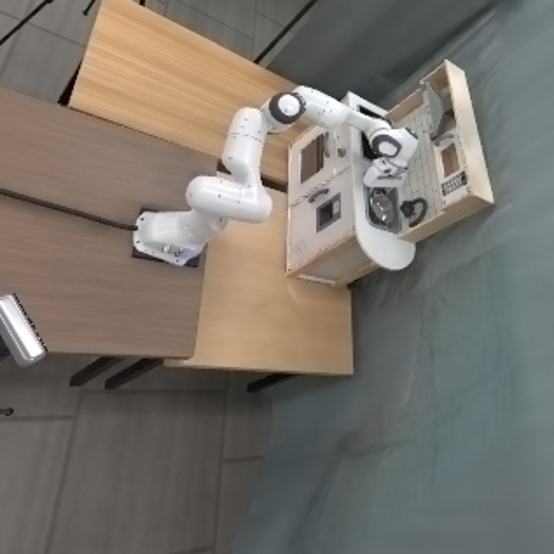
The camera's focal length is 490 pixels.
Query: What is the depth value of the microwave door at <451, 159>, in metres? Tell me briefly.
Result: About 1.62 m from the camera.
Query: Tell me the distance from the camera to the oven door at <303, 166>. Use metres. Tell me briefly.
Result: 2.19 m, roughly.
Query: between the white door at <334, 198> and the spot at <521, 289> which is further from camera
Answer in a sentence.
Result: The white door at <334, 198> is farther.
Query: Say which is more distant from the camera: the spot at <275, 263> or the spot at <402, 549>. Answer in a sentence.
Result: The spot at <275, 263> is the farther one.
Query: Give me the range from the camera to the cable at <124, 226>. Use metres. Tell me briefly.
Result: 1.73 m or so.
